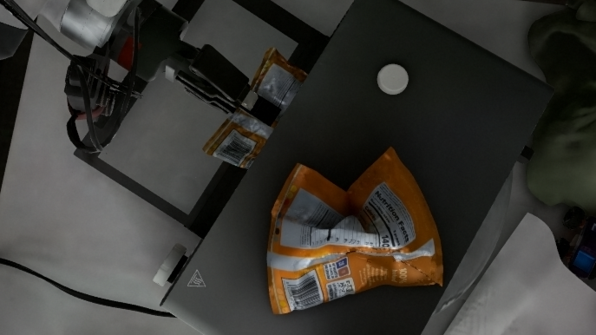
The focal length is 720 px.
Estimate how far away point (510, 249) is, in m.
0.80
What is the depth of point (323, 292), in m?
0.60
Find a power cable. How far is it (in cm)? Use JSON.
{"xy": [121, 305], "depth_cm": 77.4}
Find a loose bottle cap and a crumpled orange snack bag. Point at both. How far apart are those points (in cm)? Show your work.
Loose bottle cap: at (397, 75), depth ≈ 65.4 cm
Crumpled orange snack bag: at (316, 255), depth ≈ 57.8 cm
Difference in the image plane ≈ 17.0 cm
Depth difference = 65.4 − 57.8 = 7.6 cm
Straight-line distance = √(difference in the image plane² + depth difference²) = √(17.0² + 7.6²) = 18.6 cm
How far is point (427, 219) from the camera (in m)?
0.58
